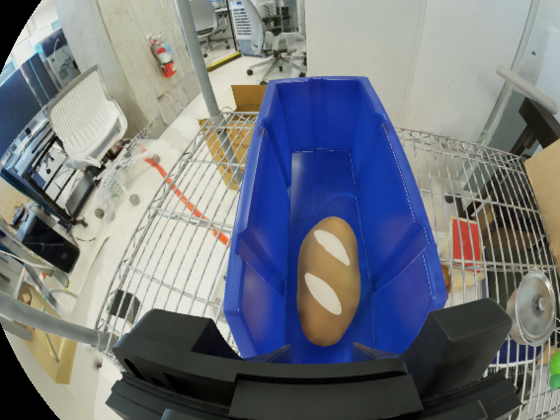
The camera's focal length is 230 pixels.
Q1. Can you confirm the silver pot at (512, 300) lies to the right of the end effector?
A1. yes

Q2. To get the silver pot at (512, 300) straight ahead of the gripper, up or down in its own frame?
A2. down

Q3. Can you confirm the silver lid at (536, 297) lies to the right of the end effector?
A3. yes

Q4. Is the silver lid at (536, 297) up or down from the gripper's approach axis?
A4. down

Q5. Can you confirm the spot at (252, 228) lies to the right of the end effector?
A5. no

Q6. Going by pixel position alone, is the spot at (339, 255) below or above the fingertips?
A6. above

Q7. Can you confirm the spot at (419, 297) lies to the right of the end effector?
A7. yes

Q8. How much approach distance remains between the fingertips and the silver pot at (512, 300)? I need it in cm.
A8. around 6.4 centimetres

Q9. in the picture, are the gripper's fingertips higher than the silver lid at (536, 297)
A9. no

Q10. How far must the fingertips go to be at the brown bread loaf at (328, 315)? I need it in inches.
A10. around 2.4 inches

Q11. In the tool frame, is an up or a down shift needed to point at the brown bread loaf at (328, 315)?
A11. down

